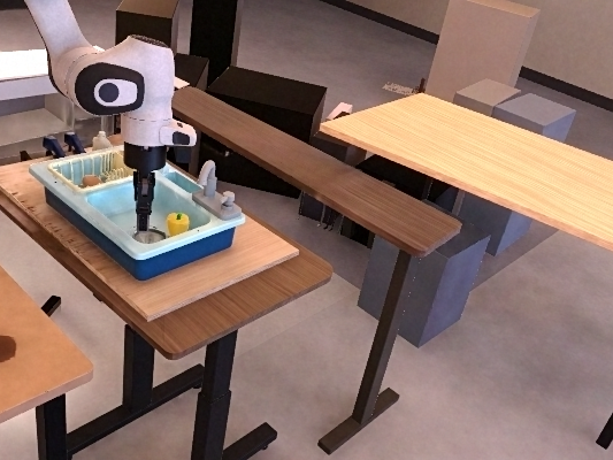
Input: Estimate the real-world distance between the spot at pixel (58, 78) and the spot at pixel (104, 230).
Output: 0.28 metres.
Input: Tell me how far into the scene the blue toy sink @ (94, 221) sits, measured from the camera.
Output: 1.22 metres.
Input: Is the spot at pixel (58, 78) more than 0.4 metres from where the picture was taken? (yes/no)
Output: Yes.
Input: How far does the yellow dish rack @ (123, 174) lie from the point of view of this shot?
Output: 1.42 metres.
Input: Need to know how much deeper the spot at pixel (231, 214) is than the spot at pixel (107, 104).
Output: 0.25 metres.
